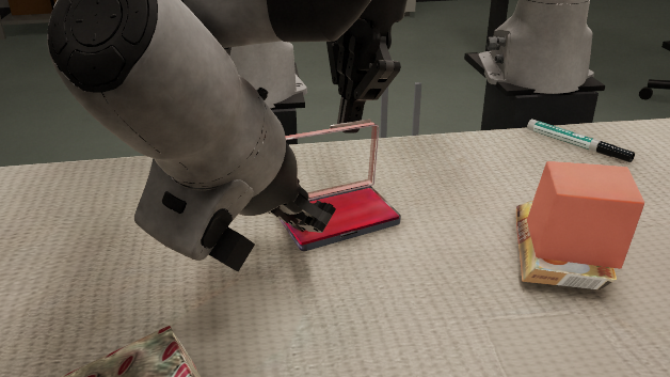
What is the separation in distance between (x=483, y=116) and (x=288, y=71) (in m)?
0.401

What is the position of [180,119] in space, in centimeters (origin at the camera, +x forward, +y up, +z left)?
(35.6, 4.0, 8.9)

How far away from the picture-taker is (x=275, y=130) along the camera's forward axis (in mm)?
453

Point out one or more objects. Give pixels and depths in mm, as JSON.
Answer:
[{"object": "yellow snack box", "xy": [551, 269], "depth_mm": 552}, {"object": "black marker cap", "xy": [603, 147], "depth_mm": 799}, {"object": "salmon pink cube", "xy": [579, 202], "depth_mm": 533}]

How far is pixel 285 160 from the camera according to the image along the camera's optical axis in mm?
487

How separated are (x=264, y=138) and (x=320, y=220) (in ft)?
0.405

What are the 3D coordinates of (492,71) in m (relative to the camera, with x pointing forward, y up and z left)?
(1.074, 0.206, -0.276)

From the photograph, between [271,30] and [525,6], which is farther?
[525,6]

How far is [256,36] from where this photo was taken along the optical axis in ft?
1.330

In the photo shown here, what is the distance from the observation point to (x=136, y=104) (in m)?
0.335

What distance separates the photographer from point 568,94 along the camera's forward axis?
1.006 meters

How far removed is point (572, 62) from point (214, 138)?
778mm

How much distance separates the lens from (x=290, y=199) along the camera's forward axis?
513 millimetres

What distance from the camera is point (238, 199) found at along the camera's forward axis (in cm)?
44.6

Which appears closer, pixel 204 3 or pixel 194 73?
pixel 194 73

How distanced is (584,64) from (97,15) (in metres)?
0.883

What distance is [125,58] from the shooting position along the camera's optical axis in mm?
320

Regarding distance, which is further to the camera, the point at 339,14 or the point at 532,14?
the point at 532,14
